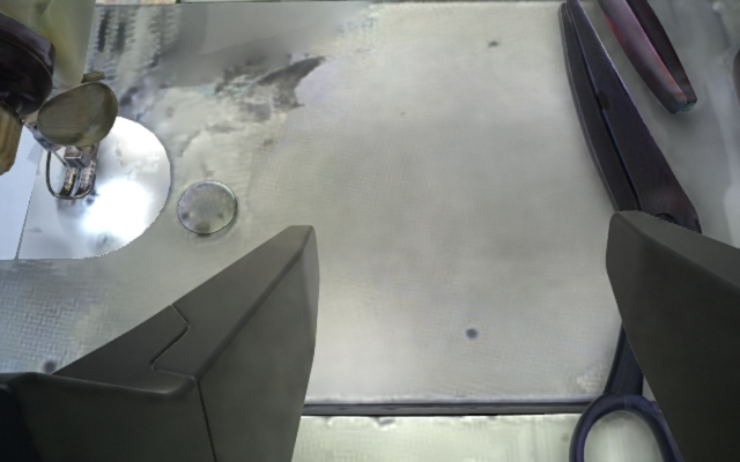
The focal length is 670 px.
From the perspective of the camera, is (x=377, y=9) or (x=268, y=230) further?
(x=377, y=9)

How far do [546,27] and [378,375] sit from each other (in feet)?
0.563

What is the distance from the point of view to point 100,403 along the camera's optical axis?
45 millimetres

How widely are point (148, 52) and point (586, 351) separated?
0.221 metres

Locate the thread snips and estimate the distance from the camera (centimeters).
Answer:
(657,51), 27.8 centimeters

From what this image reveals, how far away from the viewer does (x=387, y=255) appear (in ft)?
0.832

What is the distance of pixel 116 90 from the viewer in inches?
11.31

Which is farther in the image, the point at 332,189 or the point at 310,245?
the point at 332,189

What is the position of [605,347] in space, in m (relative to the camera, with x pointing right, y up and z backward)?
(0.084, -0.041, -0.238)

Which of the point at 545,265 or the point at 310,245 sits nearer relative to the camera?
the point at 310,245

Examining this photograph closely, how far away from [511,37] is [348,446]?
7.32 inches

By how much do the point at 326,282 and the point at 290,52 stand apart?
0.109 metres

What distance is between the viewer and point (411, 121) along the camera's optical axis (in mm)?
278

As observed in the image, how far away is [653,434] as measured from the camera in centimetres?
22.2

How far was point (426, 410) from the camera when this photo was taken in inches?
9.58

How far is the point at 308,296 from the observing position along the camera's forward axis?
9.8 cm

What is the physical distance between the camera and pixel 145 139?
277mm

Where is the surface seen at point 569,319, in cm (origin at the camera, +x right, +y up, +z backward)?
(7.2, -3.2, -24.2)
